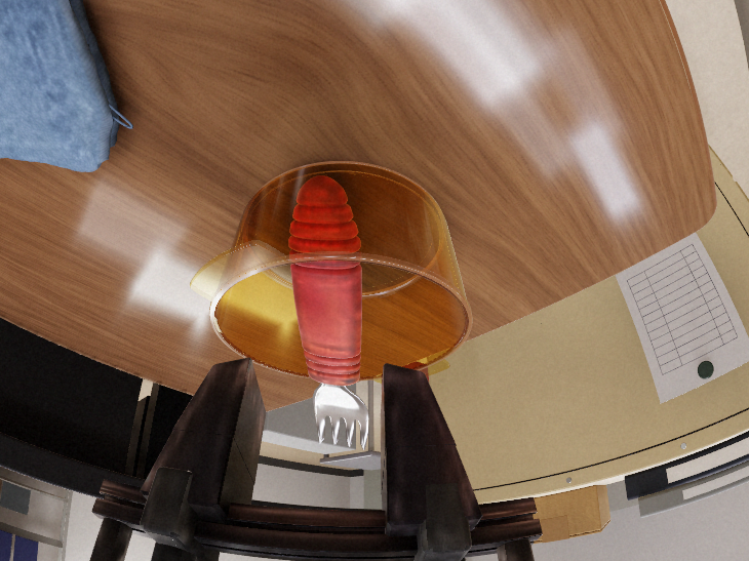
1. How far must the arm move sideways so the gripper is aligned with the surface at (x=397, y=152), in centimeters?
The lateral shift required before the jaws line up with the surface at (x=397, y=152) is 2.2 cm to the right.
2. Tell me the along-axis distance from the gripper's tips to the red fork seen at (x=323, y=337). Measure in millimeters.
For the fingertips to be even with the red fork seen at (x=323, y=337), the arm must advance 31 mm.
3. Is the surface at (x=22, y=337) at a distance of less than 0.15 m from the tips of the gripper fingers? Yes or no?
No.
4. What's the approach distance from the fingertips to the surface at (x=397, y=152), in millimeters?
In the pointing direction, the distance still to close between the jaws and the surface at (x=397, y=152) is 46 mm.
